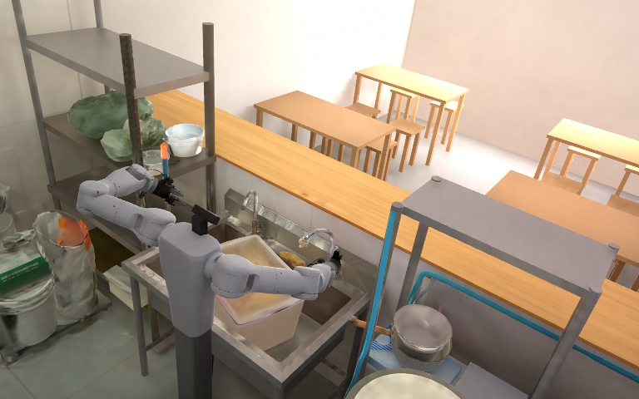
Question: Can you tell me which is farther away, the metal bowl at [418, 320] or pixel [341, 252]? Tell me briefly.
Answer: Pixel [341, 252] is deeper.

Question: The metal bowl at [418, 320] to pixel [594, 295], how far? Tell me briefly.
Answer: My estimate is 0.81 m.

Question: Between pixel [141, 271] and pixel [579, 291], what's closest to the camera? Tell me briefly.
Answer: It looks like pixel [579, 291] is nearer.

